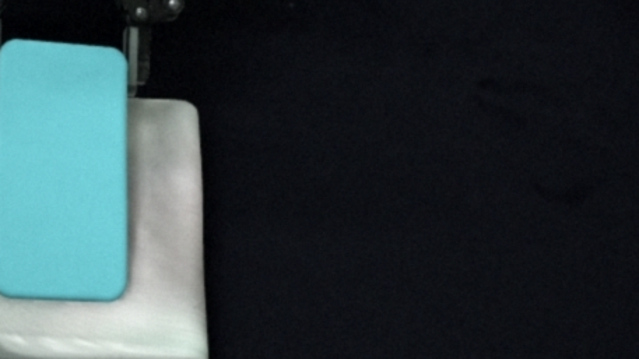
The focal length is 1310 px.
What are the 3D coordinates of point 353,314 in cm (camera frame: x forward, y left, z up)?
(74.0, -1.9, -7.7)

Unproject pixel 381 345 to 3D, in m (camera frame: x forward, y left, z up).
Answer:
(0.732, -0.034, -0.093)

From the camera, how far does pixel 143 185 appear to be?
72.6 centimetres

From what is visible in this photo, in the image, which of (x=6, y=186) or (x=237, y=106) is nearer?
(x=6, y=186)

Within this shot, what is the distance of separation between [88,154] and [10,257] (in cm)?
7.0

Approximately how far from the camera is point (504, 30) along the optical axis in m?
0.883

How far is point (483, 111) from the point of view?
84.0 cm

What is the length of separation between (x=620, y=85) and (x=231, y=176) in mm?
275

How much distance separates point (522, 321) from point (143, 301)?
0.222 m

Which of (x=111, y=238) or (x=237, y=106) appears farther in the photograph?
(x=237, y=106)

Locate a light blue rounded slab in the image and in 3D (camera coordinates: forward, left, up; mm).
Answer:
[46, 162], at (693, 145, 9)

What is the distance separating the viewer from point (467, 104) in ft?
2.760

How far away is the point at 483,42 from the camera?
2.864 feet

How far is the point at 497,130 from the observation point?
834 millimetres

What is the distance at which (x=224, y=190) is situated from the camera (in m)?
0.770

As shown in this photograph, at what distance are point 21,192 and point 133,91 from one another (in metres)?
0.086

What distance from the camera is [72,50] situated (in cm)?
71.3
